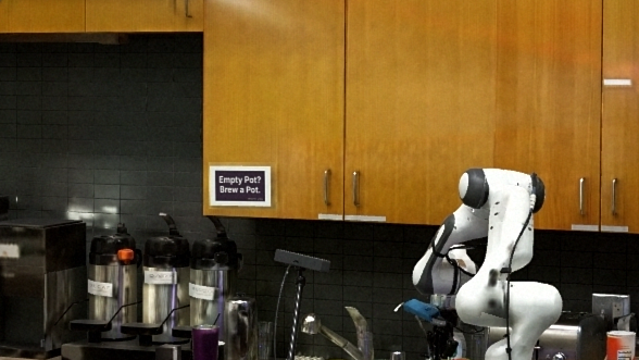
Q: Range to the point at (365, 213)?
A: 5.10 meters
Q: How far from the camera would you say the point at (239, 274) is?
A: 5.60 meters
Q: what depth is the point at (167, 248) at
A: 5.42 meters
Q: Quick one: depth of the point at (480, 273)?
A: 4.26 meters
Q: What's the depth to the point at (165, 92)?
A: 5.67 meters
